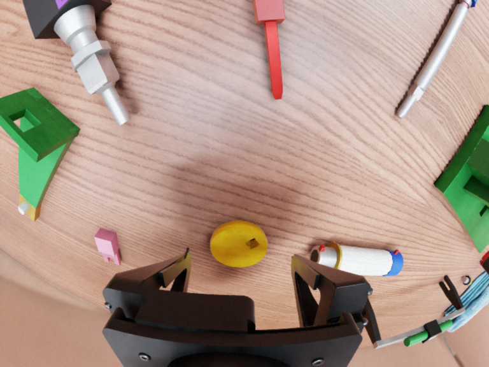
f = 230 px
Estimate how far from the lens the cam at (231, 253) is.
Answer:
0.198m
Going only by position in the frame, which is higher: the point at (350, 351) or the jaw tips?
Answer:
the jaw tips
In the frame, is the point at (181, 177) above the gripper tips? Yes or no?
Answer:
yes
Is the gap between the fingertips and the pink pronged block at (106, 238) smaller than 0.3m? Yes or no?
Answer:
yes
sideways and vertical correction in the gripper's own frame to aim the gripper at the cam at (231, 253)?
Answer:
left by 0.009m, then down by 0.011m
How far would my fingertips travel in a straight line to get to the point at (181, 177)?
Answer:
0.079m
